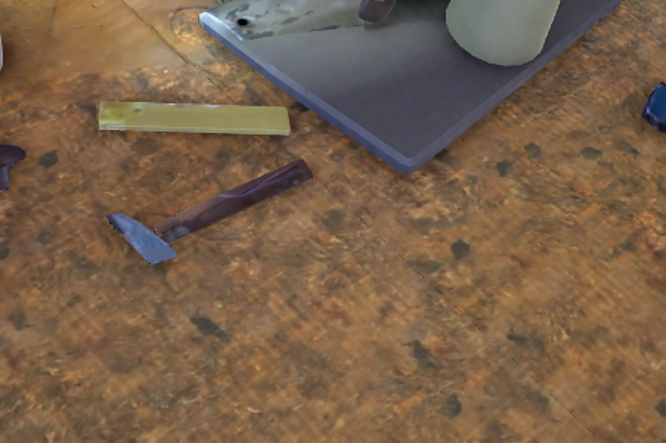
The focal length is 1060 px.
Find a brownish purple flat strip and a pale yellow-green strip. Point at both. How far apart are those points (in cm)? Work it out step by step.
Brownish purple flat strip: at (273, 183), depth ≈ 56.9 cm
Pale yellow-green strip: at (185, 118), depth ≈ 59.0 cm
Difference in the image plane ≈ 6.2 cm
Depth difference = 59.0 - 56.9 = 2.1 cm
Straight-line distance = √(difference in the image plane² + depth difference²) = √(6.2² + 2.1²) = 6.5 cm
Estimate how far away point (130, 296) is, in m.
0.516
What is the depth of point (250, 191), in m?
0.564
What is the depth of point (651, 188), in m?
0.600
